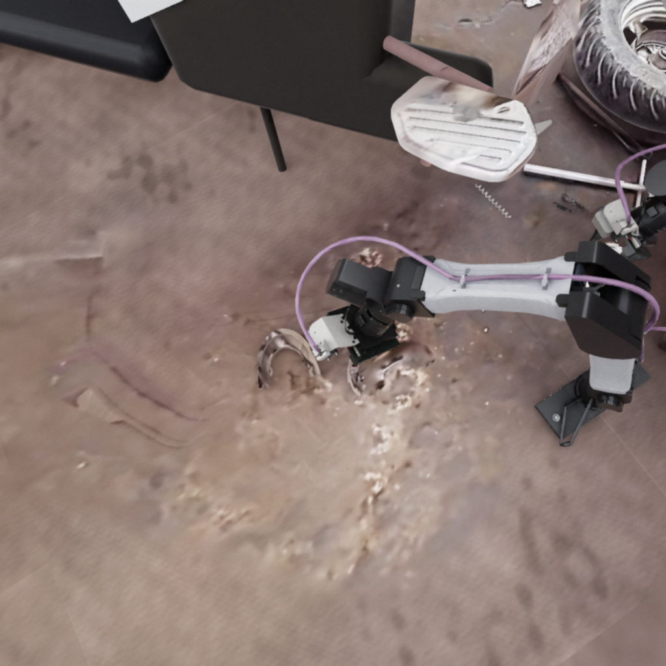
camera-nearest of the spot at (x=215, y=84) and the t-handle wrench at (x=610, y=183): the spot at (x=215, y=84)
depth of the brake shoe at (x=280, y=335): 0.91 m
the spot at (x=655, y=210) distance from viewpoint: 0.77 m
lens-to-spot at (x=268, y=50) distance: 0.70 m
